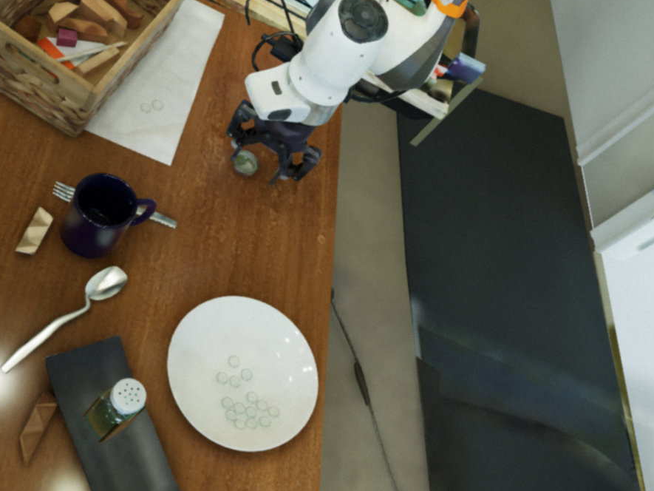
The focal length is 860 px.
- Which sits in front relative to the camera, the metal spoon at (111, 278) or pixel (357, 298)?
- The metal spoon at (111, 278).
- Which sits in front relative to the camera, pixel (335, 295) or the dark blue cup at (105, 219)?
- The dark blue cup at (105, 219).
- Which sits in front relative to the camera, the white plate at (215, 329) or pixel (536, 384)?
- The white plate at (215, 329).
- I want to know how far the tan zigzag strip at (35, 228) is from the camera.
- 112.4 centimetres.
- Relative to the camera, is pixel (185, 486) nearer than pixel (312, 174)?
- Yes.
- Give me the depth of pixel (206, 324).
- 117.9 centimetres.
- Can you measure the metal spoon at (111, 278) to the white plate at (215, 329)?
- 15.8 centimetres.
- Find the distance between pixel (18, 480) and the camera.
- 99.5 centimetres.
